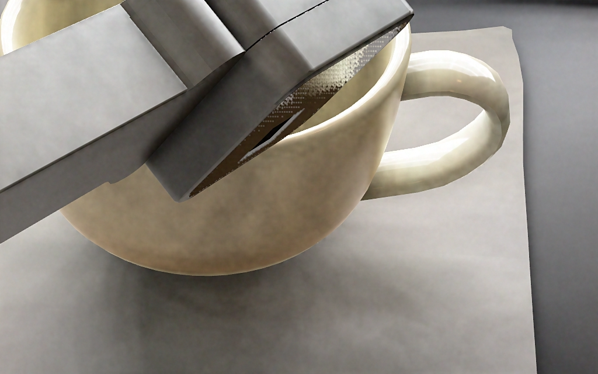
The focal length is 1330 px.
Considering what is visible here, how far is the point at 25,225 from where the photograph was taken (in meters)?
0.205

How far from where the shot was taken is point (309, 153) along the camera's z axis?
0.303 meters

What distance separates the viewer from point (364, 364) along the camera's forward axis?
338 millimetres

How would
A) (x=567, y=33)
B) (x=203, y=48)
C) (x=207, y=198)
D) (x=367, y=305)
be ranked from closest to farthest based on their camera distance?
(x=203, y=48) < (x=207, y=198) < (x=367, y=305) < (x=567, y=33)

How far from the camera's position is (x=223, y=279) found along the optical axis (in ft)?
1.183

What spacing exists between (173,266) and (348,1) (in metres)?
0.122

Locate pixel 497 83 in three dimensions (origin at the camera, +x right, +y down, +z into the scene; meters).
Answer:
(0.051, -0.026, 0.339)

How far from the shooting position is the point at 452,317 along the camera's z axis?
0.351m

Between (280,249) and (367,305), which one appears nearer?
(280,249)

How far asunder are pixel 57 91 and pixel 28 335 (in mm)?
168

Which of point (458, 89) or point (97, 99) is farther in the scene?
point (458, 89)

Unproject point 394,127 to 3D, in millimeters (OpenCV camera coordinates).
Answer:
(29, -18, 409)

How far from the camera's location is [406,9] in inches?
9.13

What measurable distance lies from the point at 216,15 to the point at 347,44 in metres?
0.023

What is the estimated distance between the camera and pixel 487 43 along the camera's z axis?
443mm

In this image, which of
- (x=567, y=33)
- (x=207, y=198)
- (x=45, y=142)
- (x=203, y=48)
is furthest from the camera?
(x=567, y=33)

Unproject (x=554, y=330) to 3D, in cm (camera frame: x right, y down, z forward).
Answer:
(6.7, 3.8, 35.2)

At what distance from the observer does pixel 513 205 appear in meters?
0.384

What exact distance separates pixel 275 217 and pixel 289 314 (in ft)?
0.149

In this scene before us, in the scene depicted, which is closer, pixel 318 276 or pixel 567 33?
pixel 318 276

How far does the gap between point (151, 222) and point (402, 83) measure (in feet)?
0.230

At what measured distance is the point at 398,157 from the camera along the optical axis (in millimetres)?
362

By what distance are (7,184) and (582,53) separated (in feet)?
0.997
